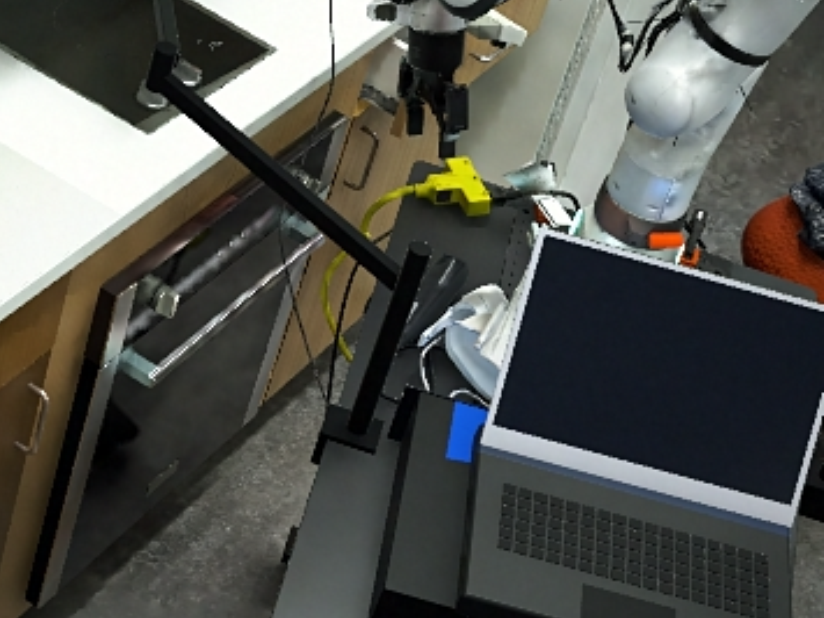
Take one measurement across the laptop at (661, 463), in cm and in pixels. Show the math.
True span ≈ 38.2 cm
Edge pixels: (487, 416), (798, 501)
Apparent span = √((798 − 487)² + (501 − 416)²) = 322 px
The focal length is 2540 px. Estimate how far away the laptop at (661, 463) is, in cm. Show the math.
Distance = focal length × true span ÷ apparent span = 2540 × 38.2 ÷ 322 = 301.3 cm
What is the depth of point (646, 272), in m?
2.972
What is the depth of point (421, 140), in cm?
407.9
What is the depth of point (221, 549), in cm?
401.0
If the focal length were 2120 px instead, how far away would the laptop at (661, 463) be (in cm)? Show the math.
Distance = focal length × true span ÷ apparent span = 2120 × 38.2 ÷ 322 = 251.5 cm
